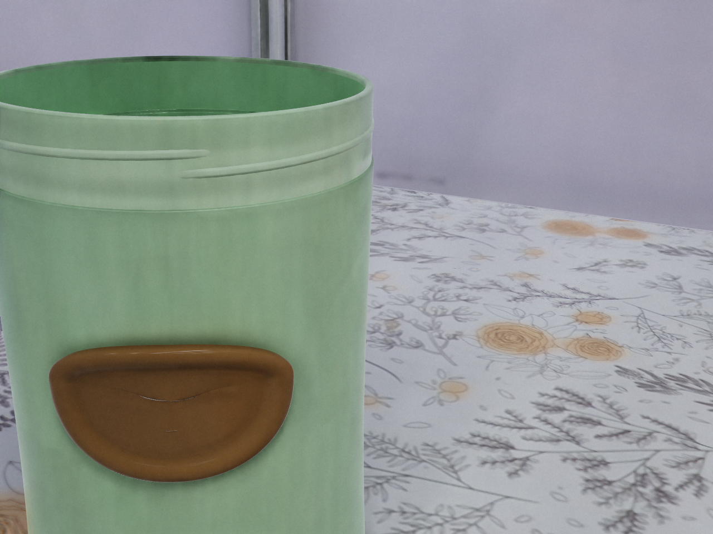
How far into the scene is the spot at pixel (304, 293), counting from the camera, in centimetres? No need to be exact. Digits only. 21
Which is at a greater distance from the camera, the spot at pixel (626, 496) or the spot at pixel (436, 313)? spot at pixel (436, 313)
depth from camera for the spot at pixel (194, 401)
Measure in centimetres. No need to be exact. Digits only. 20
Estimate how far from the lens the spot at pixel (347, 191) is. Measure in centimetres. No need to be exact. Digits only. 21
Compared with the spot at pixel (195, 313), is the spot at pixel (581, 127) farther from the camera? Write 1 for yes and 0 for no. 1
